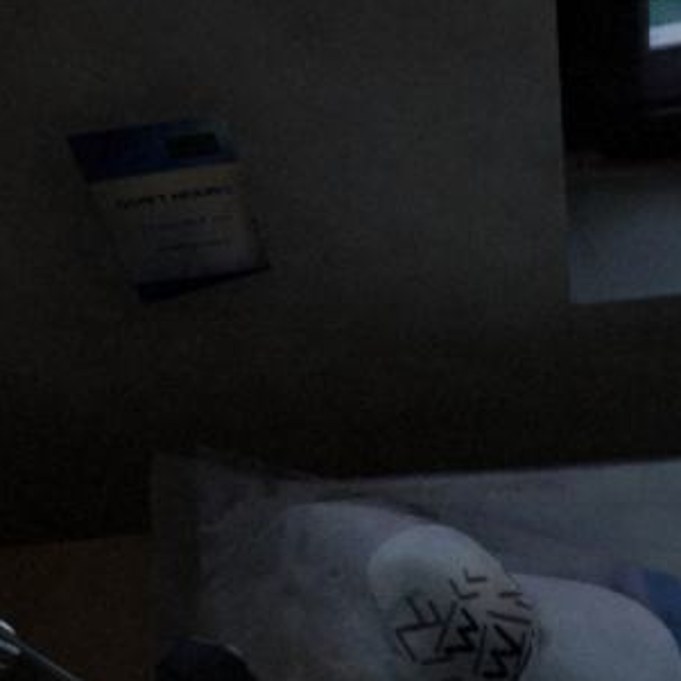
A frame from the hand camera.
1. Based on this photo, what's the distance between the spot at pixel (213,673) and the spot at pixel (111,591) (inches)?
30.9 inches.
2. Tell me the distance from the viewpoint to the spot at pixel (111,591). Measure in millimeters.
1009 millimeters.
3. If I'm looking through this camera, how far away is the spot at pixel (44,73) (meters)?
0.988 meters.
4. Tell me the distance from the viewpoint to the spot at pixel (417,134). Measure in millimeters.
1018 millimeters.
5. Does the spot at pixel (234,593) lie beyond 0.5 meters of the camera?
Yes.
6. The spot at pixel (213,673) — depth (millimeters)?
241 millimeters.
